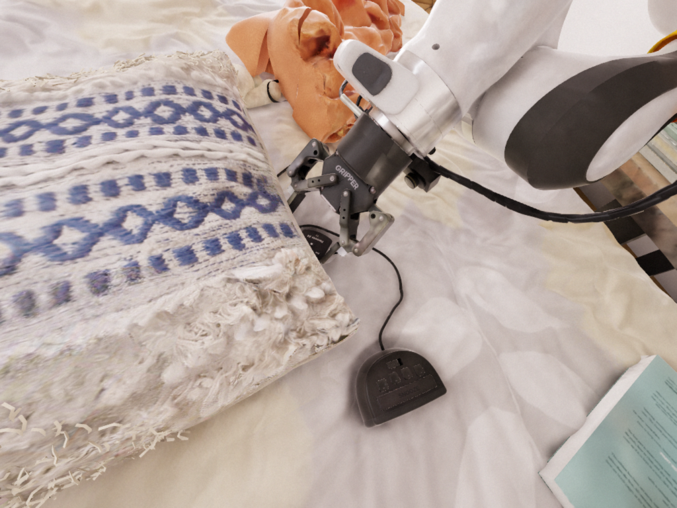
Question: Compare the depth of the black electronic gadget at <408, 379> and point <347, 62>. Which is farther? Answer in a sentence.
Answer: That would be the black electronic gadget at <408, 379>.

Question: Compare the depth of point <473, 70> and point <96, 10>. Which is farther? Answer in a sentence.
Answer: That would be point <96, 10>.

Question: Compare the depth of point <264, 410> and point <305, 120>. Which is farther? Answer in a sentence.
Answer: That would be point <305, 120>.

